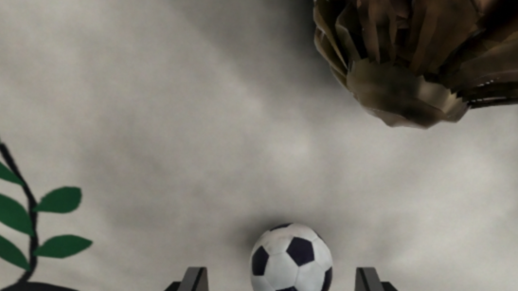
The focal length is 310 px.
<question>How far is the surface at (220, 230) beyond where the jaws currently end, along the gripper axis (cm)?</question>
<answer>It's 2.1 centimeters.</answer>
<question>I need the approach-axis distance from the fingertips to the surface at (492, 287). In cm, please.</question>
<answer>Roughly 3.1 centimeters.</answer>
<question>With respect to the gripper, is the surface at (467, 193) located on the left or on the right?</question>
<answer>Right, as far as I can tell.</answer>
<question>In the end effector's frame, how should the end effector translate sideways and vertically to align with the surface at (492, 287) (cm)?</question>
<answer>Go 11.2 centimeters to the right and 3.0 centimeters down.</answer>
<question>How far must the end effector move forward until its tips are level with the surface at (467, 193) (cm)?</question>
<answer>I'd say 1.2 centimeters.</answer>
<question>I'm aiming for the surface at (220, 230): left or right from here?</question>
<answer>Going by the photo, left.</answer>
